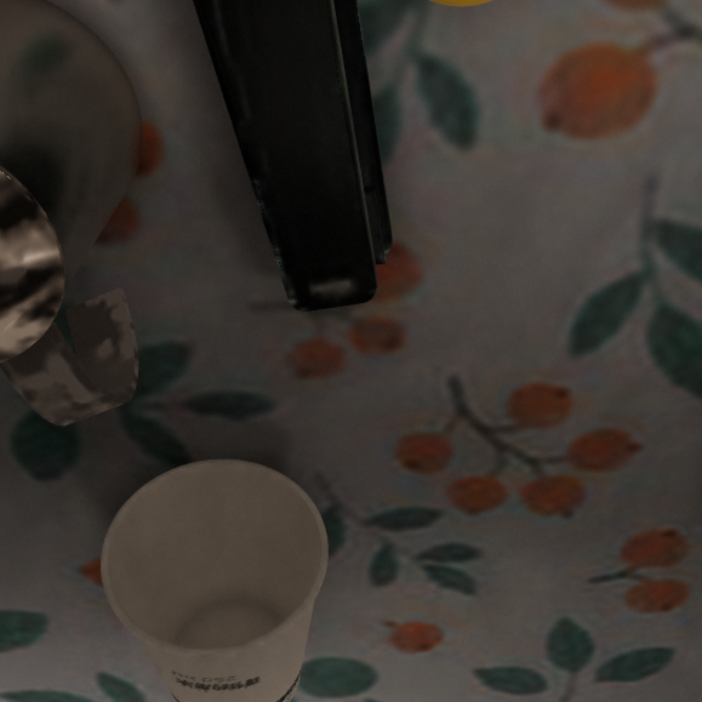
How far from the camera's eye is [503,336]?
0.333 m

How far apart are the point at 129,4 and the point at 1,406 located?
152 mm

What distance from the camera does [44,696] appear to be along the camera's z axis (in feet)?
1.511

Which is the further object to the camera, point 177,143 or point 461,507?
point 461,507

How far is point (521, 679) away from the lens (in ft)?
1.499

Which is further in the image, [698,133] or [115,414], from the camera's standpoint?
[115,414]

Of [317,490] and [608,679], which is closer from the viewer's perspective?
[317,490]

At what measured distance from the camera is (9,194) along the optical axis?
0.700ft

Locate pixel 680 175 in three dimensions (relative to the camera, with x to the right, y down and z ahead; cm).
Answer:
(9.4, -5.0, 29.7)

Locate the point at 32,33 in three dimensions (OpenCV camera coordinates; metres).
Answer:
(-0.077, -0.076, 0.246)

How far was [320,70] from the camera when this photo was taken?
23.4 cm

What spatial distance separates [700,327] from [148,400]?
18.2 cm

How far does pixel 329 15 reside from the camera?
0.740 feet

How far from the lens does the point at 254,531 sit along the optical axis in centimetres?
38.7

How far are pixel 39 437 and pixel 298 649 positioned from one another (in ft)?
0.385

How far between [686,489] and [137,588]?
0.664 feet

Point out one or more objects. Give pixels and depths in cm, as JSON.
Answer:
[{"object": "white paper cup", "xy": [207, 594], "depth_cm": 41.1}]

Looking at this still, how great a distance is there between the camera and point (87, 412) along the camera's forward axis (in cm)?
26.2
